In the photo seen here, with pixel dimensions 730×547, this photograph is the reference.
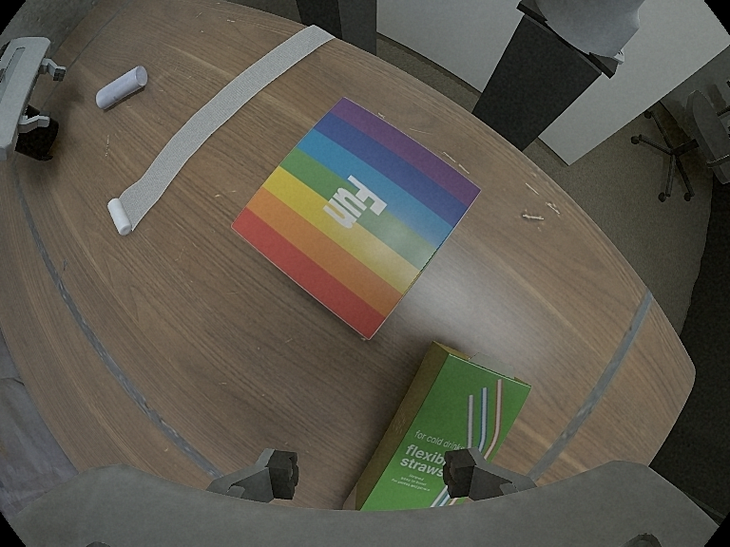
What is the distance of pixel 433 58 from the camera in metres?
1.095

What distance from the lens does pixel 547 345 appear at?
0.247 meters

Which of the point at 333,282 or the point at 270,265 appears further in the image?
the point at 270,265

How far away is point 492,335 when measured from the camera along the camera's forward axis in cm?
24.9

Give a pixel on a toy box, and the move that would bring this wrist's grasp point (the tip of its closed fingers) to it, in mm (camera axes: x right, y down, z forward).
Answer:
[356, 184], offset (-6, -127, 11)

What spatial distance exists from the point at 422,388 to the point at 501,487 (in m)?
0.132

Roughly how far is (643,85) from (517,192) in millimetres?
888

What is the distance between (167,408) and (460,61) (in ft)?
4.712

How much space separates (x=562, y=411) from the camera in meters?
0.242

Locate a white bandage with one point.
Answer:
(183, 149)

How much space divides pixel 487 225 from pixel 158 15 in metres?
0.618

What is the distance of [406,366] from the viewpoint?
250mm

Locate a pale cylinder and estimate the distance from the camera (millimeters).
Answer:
(137, 76), 255 millimeters

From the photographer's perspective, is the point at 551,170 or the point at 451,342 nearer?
the point at 451,342

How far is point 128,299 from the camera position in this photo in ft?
0.854

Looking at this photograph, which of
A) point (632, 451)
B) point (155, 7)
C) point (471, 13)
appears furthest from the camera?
point (471, 13)

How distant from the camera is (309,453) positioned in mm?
247

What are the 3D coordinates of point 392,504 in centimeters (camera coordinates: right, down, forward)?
(2.1, 18.4, 18.8)

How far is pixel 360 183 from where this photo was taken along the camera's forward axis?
12.9 cm

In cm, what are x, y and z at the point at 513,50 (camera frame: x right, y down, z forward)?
(23.8, -35.6, 34.5)
